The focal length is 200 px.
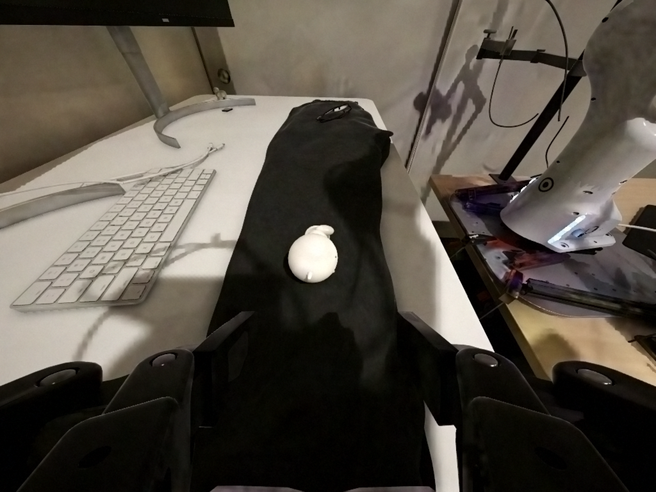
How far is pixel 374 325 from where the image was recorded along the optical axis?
16.8 cm

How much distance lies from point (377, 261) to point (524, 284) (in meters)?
0.422

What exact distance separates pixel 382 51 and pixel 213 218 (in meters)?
1.062

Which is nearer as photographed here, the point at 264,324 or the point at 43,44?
the point at 264,324

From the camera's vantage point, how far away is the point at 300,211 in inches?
10.88

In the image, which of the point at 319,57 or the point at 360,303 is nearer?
the point at 360,303

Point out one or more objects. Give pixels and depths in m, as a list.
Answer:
- small white round figurine (304, 257): 0.169 m
- white keyboard (157, 216): 0.282 m

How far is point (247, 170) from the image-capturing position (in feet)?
1.294

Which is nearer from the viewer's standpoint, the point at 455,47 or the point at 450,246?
the point at 450,246

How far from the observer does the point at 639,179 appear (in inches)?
29.76

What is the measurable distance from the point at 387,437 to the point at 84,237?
384mm

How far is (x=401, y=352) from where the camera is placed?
87 millimetres

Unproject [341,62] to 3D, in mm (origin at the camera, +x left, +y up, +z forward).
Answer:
(-62, 823, 890)

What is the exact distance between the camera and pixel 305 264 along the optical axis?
16.9 centimetres

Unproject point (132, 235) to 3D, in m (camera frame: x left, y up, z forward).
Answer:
(0.251, 0.014, 0.255)

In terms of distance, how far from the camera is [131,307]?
7.82 inches

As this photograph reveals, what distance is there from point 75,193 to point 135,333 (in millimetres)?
290

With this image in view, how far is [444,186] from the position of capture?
28.57 inches
